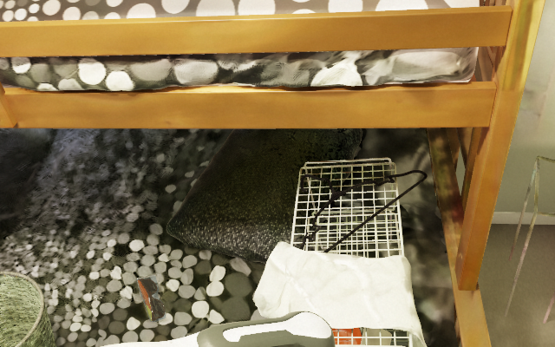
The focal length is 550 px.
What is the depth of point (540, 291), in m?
2.419
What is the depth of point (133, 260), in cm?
171.4
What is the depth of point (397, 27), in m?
0.950
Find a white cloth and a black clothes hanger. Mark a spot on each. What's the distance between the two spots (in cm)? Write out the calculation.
White cloth: pixel (389, 304), depth: about 107.8 cm
Black clothes hanger: pixel (332, 199), depth: about 134.2 cm
Offset in the image plane: about 21.2 cm
Depth offset = 134.2 - 107.8 = 26.4 cm
Distance = sqrt(offset in the image plane^2 + depth offset^2) = sqrt(21.2^2 + 26.4^2) = 33.9 cm
